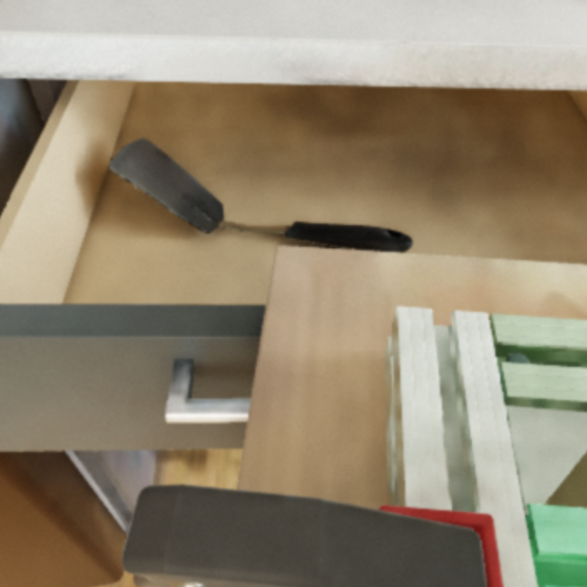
What's the z-distance of the point at [534, 10] from the camera? Tell me briefly.
=> Roughly 0.448 metres.
Which is further into the scene, the point at [577, 314] or the black spatula at [197, 212]? Tell me briefly.
=> The farther one is the black spatula at [197, 212].
Does the point at [142, 559] appear closer to the camera than the point at [67, 431] in this picture? (Y/N)
=> Y
camera to the point at [447, 177] distance pls
Tell me briefly.
=> 0.599 metres or so.
the depth at the point at [65, 339]? Tell me briefly.
=> Around 0.302 metres.
In three-dimensional space, how far apart are the black spatula at [197, 212] and the point at [142, 559]? Tell me briefly.
=> It's about 0.421 metres.
